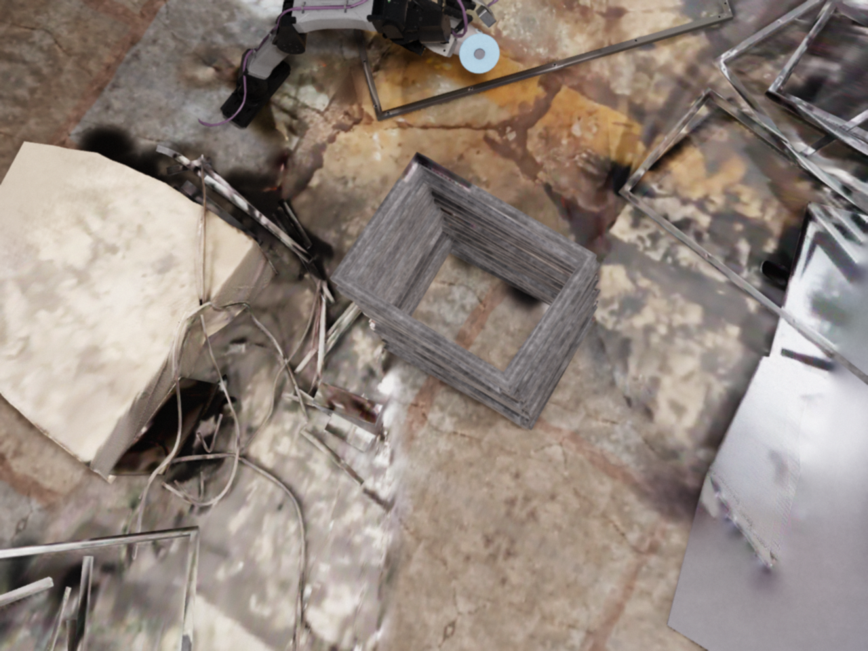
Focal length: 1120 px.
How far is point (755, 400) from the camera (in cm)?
247.6
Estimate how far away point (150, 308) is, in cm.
257.5
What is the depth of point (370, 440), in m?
2.55
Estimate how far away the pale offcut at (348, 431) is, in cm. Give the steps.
True span ≈ 11.4 cm
Opposite edges: (328, 420), (371, 444)
Apparent span = √((371 - 328)² + (444 - 420)²) = 49 px
Depth = focal length · true span / apparent span = 1120 · 11.4 / 49 = 260.6 cm
